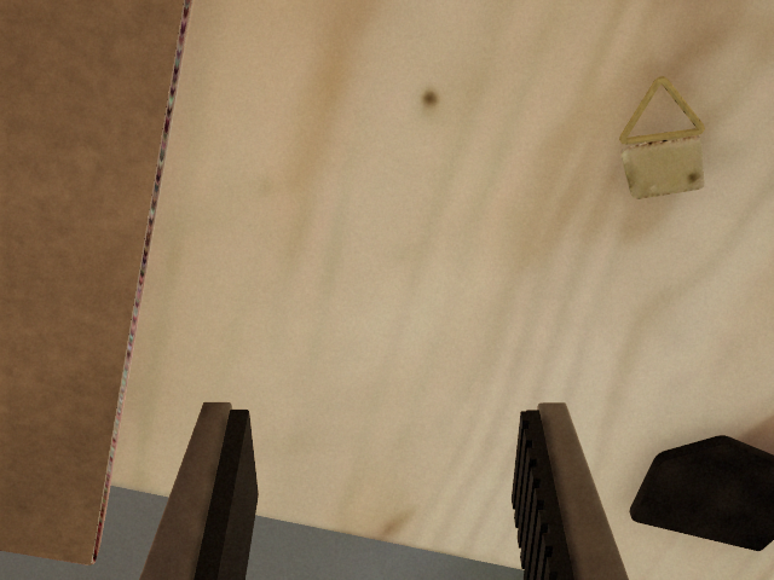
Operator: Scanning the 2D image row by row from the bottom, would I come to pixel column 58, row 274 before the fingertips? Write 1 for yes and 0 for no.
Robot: 0
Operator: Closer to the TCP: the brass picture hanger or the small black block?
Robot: the brass picture hanger
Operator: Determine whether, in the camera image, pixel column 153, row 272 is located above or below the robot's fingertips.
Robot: above
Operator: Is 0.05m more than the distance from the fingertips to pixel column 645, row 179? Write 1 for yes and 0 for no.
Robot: 0
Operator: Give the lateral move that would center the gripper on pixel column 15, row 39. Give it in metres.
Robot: left: 0.059m
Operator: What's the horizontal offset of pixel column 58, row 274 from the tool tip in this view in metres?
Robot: left: 0.061m
